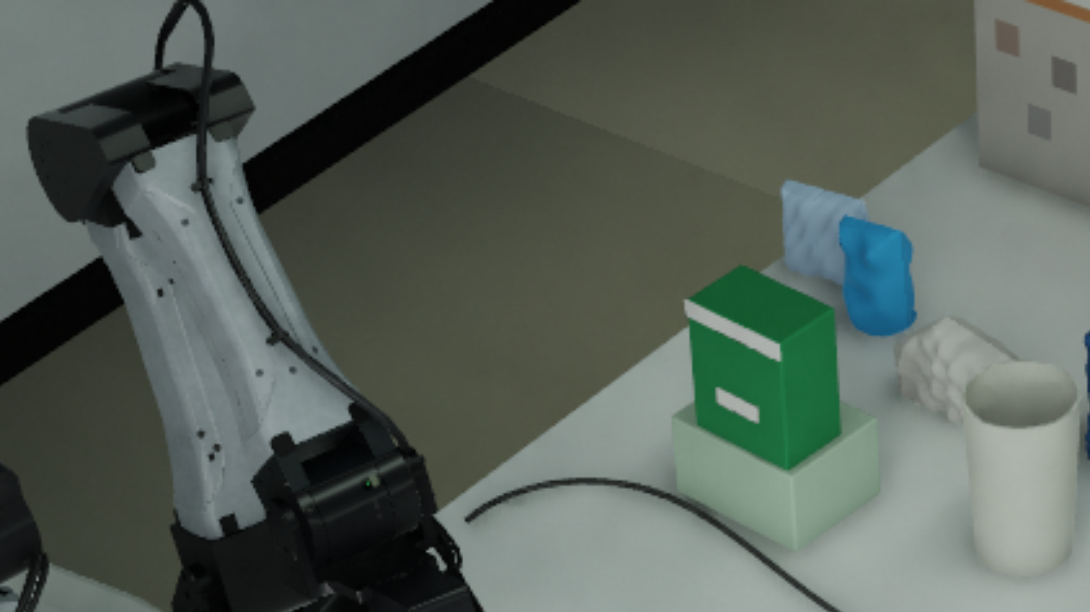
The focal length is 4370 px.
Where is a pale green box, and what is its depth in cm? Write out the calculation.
Position in the image: (783, 517)
Endpoints: (677, 476), (880, 476)
Apparent size = 880 - 677 = 203 px
Actual size: about 12.8 cm
Distance from the camera = focal length * actual size / apparent size = 4370 * 12.8 / 203 = 275.5 cm
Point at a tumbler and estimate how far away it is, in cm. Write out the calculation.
Position in the image: (1021, 466)
Endpoints: (1021, 359), (1021, 575)
Apparent size = 575 - 359 = 216 px
Actual size: about 13.2 cm
Distance from the camera = focal length * actual size / apparent size = 4370 * 13.2 / 216 = 267.1 cm
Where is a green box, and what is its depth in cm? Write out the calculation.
Position in the image: (765, 360)
Endpoints: (757, 271), (768, 462)
Apparent size = sqrt((768 - 757)^2 + (462 - 271)^2) = 191 px
Actual size: about 11.7 cm
Distance from the camera = focal length * actual size / apparent size = 4370 * 11.7 / 191 = 267.7 cm
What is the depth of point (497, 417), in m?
4.11
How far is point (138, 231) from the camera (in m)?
2.43
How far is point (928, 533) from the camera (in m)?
2.71
